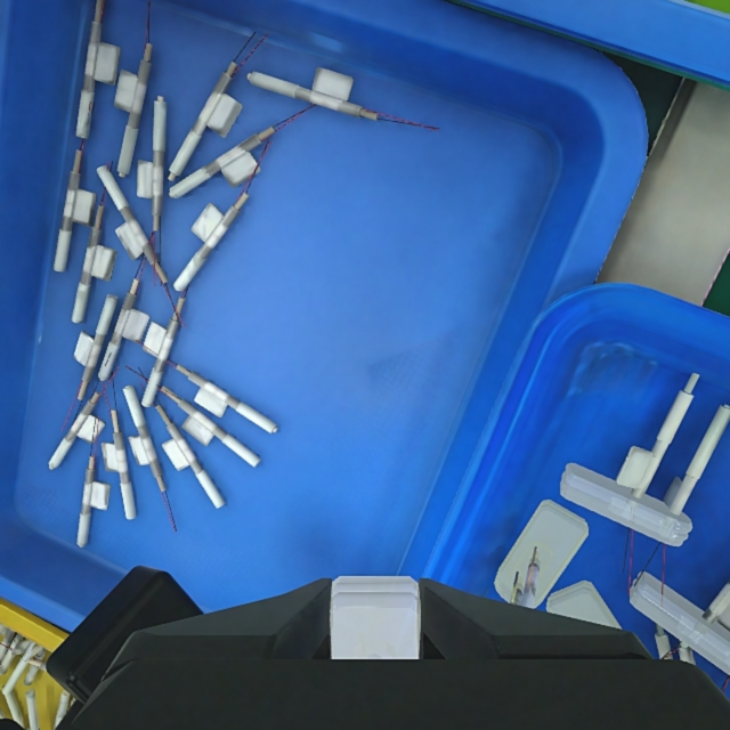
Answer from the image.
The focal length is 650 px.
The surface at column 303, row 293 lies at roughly 29 cm from the camera.
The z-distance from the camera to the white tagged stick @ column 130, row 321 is 31 cm.
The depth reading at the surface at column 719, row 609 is 24 cm.
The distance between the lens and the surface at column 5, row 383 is 33 cm.
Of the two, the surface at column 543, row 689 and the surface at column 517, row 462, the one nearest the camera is the surface at column 543, row 689.
